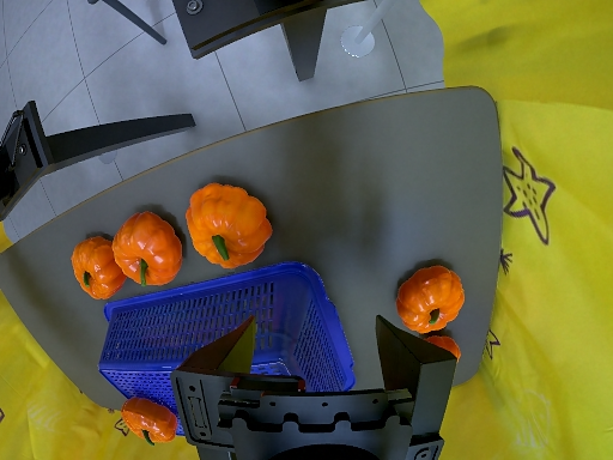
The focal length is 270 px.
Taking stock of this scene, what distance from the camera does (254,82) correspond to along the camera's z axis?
33.41 inches

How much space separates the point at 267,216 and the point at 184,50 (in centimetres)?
92.3

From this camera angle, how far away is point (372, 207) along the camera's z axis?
26.2 cm

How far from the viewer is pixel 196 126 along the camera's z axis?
911 millimetres

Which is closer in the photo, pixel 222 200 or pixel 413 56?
pixel 222 200

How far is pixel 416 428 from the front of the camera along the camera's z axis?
109mm

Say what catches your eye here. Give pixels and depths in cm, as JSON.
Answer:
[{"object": "orange pumpkin", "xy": [420, 300], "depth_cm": 25.9}, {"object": "blue plastic basket", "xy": [297, 280], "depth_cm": 28.2}, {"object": "stool", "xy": [138, 22], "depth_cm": 54.9}]

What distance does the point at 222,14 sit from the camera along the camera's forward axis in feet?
0.555

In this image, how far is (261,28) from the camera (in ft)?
0.618

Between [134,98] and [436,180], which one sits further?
[134,98]

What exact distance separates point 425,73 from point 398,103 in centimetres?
83.5

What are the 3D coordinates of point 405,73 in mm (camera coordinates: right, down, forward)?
(355, -561, 826)

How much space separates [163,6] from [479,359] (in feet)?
4.645

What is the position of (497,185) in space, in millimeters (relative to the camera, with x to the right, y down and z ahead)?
(211, -50, 248)

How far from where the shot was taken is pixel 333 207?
0.262 meters

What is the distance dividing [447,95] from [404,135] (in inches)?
2.43

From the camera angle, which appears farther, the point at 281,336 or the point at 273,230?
the point at 273,230

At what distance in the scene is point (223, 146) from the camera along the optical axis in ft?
0.777
